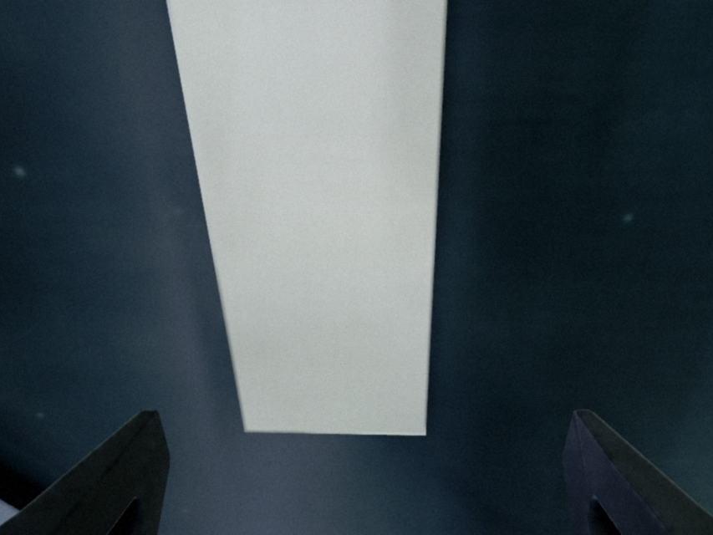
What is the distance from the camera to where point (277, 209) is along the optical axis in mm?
142

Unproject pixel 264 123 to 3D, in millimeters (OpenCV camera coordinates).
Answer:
(-19, -29, 131)

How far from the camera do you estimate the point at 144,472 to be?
11.0 cm

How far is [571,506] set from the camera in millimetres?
116

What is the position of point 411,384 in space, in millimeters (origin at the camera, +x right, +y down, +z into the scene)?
(15, 31, 171)

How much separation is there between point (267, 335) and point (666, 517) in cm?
10.3

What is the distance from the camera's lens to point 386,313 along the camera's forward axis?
0.16m

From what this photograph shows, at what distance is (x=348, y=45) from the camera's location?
0.400 ft

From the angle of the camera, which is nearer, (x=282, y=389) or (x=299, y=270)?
(x=299, y=270)

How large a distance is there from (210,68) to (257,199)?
0.096ft

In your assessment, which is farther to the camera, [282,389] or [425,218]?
[282,389]

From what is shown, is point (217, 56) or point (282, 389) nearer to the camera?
point (217, 56)

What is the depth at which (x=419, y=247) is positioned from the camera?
14.7cm

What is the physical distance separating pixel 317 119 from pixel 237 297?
5.0 cm

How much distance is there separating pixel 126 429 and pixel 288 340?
60 mm

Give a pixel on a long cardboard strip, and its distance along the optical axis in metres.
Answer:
[339,135], 0.132 metres

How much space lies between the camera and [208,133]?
5.23 inches

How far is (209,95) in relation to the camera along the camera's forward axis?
12.8 centimetres
